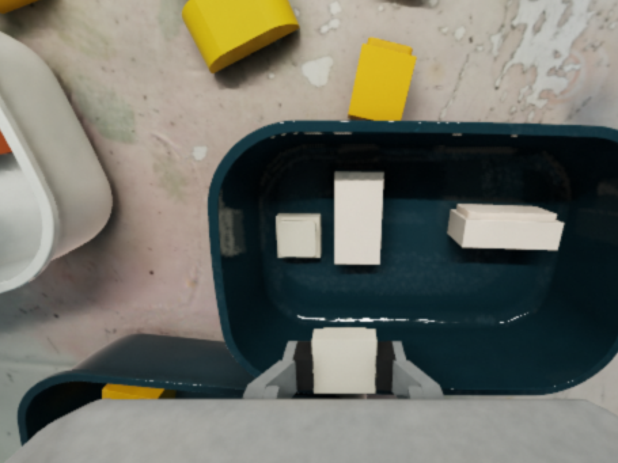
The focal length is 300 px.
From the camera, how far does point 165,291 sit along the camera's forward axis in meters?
0.267

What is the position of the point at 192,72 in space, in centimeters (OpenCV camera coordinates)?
(-7.1, -10.6, 21.4)

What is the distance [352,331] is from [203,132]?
16.9cm

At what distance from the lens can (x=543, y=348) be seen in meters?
0.194

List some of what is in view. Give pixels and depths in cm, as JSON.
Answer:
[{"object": "long white toy brick", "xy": [349, 231], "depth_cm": 20.2}]

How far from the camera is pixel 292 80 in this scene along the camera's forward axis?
0.673 ft

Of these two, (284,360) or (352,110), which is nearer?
(284,360)

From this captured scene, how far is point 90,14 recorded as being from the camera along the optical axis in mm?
214

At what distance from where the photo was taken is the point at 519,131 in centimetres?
13.3

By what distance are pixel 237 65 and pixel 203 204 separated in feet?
0.326

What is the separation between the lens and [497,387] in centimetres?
17.7

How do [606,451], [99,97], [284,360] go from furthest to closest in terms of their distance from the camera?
[99,97] > [284,360] > [606,451]

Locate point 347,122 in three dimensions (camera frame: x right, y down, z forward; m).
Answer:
(0.022, -0.053, 0.145)

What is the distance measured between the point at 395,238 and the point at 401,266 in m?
0.024

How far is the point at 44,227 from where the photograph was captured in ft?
0.609

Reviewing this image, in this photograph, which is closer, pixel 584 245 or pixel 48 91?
pixel 584 245

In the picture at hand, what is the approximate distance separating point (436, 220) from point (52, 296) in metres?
0.315

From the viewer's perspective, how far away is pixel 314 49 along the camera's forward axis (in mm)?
197
